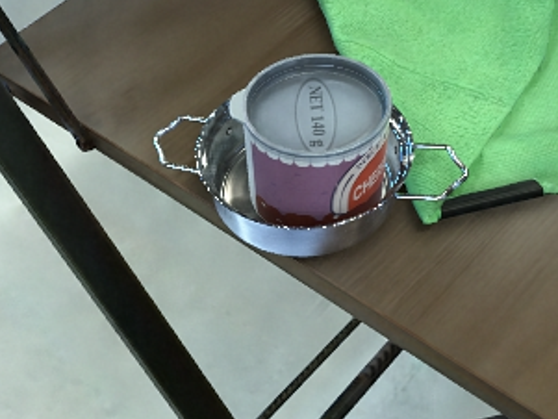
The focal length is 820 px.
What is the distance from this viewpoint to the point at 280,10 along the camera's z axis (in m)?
0.503

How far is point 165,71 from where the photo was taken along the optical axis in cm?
47.1

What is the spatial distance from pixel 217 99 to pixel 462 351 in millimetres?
194

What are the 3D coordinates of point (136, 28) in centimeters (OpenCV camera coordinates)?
(-8.7, -11.0, 49.9)

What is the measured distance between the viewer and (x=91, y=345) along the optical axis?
1.161 meters

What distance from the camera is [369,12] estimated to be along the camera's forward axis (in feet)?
1.587

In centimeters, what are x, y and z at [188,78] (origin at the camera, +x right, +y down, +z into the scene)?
(-5.2, -7.4, 46.6)

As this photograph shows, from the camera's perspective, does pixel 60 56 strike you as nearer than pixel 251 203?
No

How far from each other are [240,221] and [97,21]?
205 millimetres

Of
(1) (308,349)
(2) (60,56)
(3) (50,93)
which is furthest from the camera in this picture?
(1) (308,349)

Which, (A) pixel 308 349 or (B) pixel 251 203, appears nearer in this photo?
(B) pixel 251 203

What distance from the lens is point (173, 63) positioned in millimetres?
475

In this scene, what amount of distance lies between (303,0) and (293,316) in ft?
2.422

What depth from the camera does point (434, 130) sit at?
1.383 feet

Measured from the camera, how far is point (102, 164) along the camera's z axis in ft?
4.581

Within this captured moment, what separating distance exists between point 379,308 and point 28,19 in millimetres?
1489

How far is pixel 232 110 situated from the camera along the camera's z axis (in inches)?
14.18
